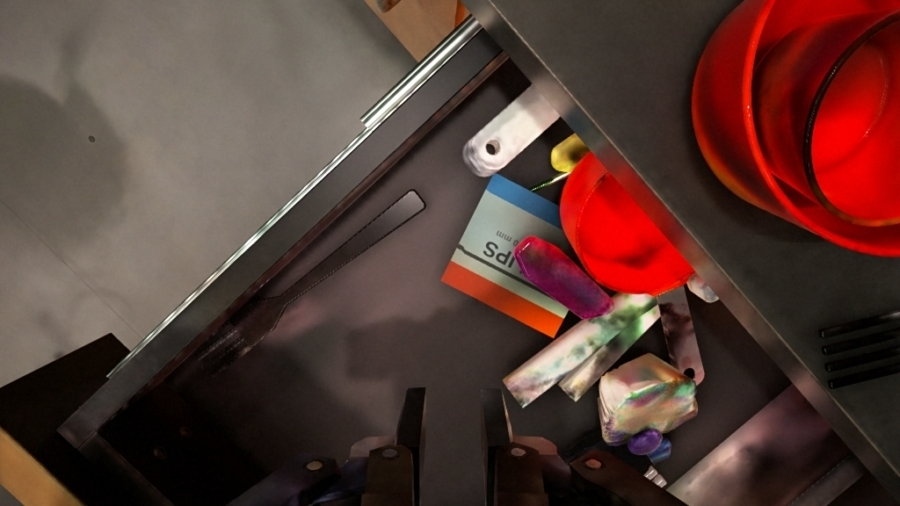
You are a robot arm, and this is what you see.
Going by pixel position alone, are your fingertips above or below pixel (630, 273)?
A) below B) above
A)
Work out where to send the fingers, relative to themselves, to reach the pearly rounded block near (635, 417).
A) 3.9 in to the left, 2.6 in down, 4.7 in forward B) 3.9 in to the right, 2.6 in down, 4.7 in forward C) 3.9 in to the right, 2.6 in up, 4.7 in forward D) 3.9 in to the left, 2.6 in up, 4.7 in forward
B)
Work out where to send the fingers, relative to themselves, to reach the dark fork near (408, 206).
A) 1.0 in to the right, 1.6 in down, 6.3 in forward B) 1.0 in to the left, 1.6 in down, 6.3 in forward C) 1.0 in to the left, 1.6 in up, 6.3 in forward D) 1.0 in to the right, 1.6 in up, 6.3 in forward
C)
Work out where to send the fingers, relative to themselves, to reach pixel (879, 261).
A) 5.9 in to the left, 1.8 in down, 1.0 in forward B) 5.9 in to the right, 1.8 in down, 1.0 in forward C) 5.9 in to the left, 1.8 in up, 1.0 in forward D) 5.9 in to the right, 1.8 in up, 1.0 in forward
D)
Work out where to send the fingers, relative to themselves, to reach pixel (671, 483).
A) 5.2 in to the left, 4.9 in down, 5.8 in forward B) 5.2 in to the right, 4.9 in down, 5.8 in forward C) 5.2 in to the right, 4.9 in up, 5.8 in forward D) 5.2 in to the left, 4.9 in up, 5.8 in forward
B)
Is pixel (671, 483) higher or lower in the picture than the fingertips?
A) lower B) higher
A)
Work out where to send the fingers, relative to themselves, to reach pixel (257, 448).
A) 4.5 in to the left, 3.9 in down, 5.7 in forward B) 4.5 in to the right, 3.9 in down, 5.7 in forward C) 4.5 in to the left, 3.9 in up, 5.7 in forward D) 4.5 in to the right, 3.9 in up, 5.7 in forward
A)
